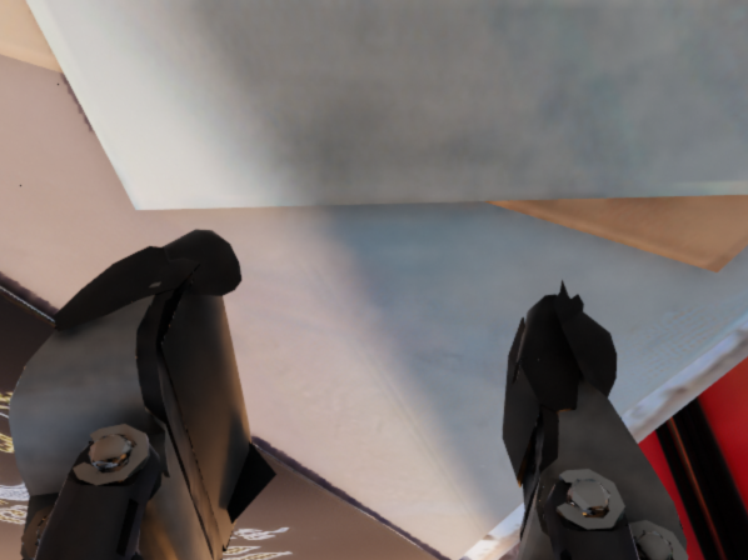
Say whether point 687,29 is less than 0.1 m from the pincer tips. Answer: Yes
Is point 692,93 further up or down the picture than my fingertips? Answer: Point 692,93 is further up in the picture.
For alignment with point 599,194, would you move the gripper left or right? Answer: Right, no doubt.
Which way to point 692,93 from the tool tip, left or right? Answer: Hmm, right.
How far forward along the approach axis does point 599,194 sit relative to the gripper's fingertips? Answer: 0.029 m or so.
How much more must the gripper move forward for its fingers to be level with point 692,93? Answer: 0.024 m or so.
